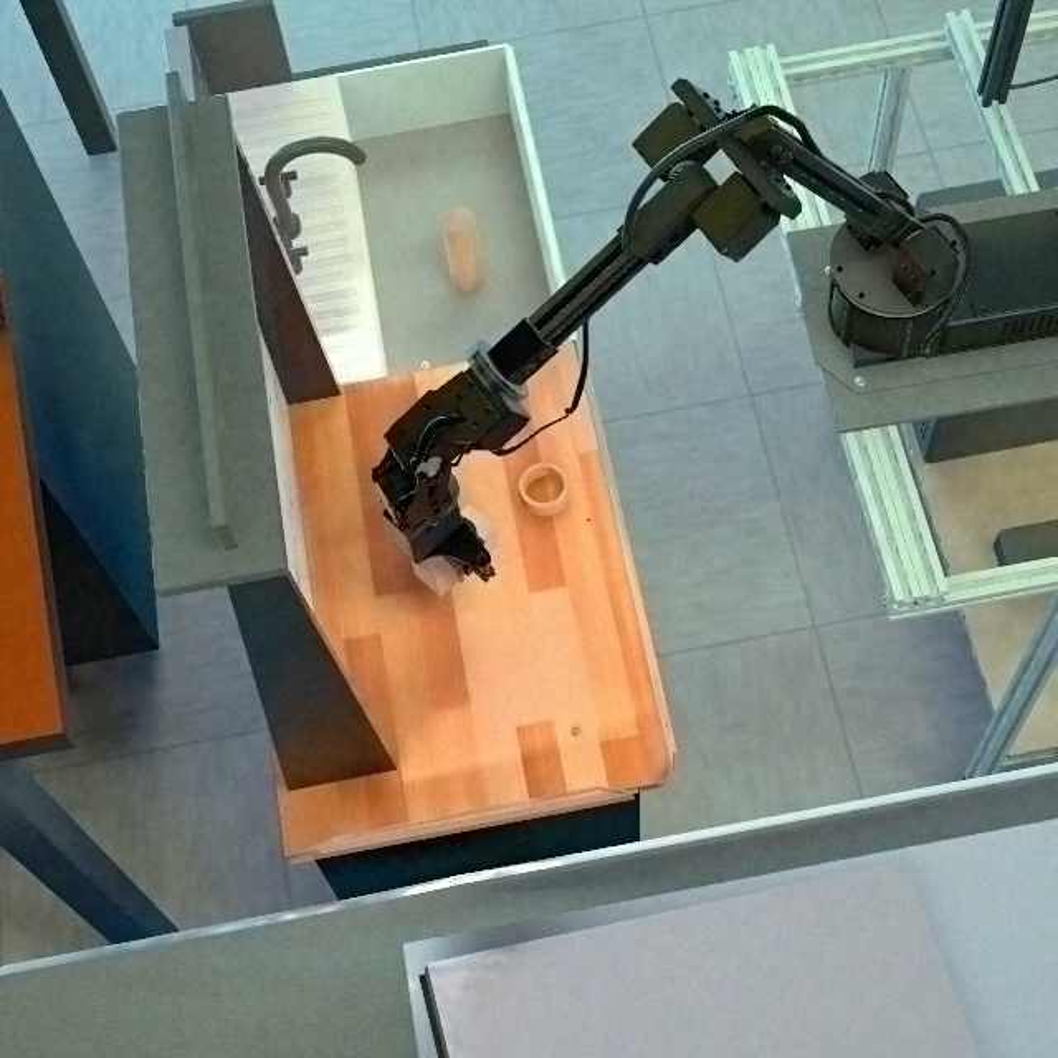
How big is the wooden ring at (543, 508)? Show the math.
Actual size ≈ 4.4 cm
Opposite edges: (544, 462), (544, 515)
Apparent size = 515 - 462 = 53 px
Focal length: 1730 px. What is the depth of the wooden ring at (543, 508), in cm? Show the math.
Distance = focal length × actual size / apparent size = 1730 × 4.4 / 53 = 143.6 cm
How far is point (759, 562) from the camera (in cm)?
195.6
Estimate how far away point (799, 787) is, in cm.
183.4
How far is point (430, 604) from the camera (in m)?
1.362
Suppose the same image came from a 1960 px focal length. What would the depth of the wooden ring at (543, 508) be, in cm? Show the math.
Distance = focal length × actual size / apparent size = 1960 × 4.4 / 53 = 162.7 cm
